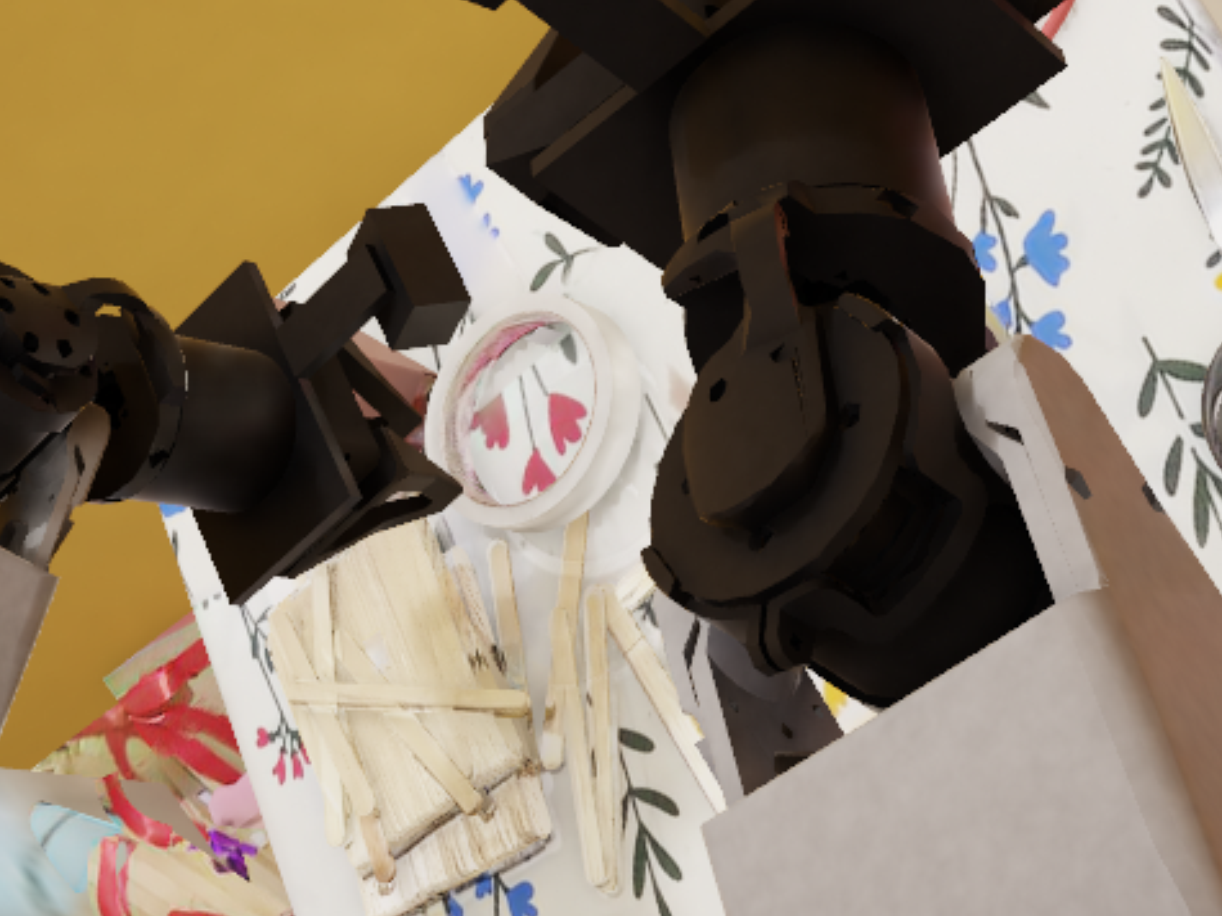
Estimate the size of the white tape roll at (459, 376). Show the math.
Physical size ≈ 9.6 cm
Edge pixels: (495, 527), (571, 299)
Apparent size = √((571 − 495)² + (527 − 299)²) = 240 px
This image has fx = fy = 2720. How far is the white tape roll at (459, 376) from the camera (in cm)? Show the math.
Distance = focal length × physical size ÷ apparent size = 2720 × 9.6 ÷ 240 = 108.8 cm
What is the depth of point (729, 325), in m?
0.556
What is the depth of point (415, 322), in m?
0.891
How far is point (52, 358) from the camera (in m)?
0.832
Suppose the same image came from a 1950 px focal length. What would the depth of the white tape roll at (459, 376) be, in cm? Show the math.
Distance = focal length × physical size ÷ apparent size = 1950 × 9.6 ÷ 240 = 78.0 cm
